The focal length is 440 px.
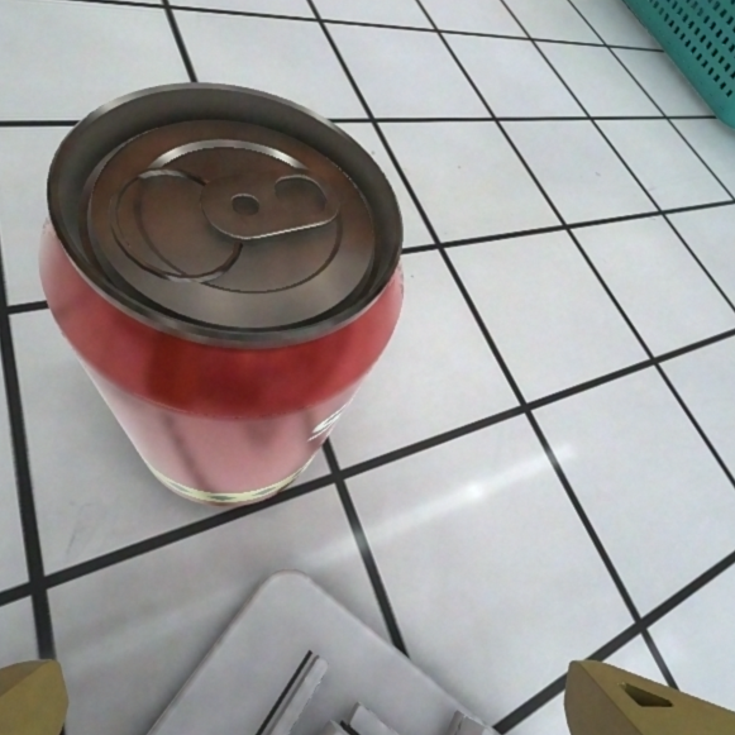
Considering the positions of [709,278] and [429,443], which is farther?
[709,278]

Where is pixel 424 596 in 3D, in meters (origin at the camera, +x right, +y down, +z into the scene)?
(0.021, 0.085, 0.163)

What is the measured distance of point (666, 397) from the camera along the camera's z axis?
0.241 meters

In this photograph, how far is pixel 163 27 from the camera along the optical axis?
25.8cm

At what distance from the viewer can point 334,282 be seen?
0.241ft

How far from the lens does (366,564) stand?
16.2 cm

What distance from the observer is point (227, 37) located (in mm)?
270

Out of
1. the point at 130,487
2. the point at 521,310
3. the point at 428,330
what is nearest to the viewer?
the point at 130,487

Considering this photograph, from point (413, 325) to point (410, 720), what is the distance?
15.3 centimetres

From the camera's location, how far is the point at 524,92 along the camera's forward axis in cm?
34.1

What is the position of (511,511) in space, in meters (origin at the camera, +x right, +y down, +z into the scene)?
(0.062, 0.062, 0.187)

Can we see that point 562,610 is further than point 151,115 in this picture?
Yes

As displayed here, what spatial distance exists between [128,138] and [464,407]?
0.164 m

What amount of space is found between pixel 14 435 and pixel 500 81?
381 mm

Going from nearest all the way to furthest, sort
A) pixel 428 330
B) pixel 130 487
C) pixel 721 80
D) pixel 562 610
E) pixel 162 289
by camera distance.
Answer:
pixel 162 289 < pixel 130 487 < pixel 562 610 < pixel 428 330 < pixel 721 80

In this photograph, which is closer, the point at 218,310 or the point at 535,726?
the point at 218,310

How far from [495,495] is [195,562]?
0.120m

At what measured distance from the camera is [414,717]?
0.138m

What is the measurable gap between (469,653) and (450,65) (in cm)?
37.3

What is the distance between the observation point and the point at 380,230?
0.276 ft

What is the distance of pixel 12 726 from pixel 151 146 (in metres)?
0.097

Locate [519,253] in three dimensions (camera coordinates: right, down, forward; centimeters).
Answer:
(9.0, -6.8, 25.9)

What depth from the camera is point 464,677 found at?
0.155 m
